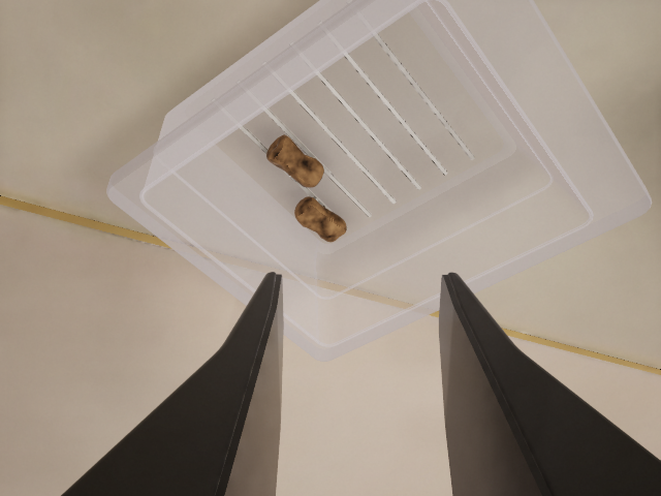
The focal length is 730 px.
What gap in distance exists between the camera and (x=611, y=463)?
84 mm

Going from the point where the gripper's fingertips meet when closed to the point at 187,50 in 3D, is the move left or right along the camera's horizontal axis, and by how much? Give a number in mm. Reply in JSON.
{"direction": "left", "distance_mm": 48}

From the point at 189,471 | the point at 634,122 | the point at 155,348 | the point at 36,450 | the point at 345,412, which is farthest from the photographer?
the point at 36,450

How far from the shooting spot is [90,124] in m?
0.233

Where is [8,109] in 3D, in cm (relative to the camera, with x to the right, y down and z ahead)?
(-10.1, -4.4, 22.8)

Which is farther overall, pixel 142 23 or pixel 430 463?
pixel 430 463

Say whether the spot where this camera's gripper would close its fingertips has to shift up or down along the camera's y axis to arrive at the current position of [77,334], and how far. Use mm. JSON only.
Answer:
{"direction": "down", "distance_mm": 26}

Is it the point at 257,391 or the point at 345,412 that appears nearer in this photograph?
the point at 257,391

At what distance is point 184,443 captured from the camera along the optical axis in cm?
8.7

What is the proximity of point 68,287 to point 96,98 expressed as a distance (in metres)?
0.092

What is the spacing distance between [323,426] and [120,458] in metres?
0.281

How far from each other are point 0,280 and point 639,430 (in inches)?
11.90

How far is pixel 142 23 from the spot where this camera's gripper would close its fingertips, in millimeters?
119

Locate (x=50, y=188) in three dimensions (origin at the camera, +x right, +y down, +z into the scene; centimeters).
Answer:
(-9.7, -2.0, 25.1)

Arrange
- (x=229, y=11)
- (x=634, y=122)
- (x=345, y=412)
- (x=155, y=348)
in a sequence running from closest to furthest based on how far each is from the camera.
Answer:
(x=229, y=11) → (x=634, y=122) → (x=155, y=348) → (x=345, y=412)

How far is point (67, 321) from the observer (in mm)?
301

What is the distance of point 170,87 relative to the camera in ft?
0.732

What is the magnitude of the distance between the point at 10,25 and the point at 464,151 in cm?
14.2

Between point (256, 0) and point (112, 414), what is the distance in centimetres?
22.5

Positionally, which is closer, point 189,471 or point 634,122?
point 189,471

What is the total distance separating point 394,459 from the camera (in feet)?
1.246

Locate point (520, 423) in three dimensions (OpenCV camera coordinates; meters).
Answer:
(0.024, 0.022, 0.091)

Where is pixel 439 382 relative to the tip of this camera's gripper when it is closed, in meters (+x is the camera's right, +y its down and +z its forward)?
(0.044, 0.051, 0.195)

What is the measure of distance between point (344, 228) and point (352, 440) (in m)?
0.156

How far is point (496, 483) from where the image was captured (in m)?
0.098

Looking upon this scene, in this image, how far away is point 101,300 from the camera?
0.957 feet

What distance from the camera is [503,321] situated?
0.302m
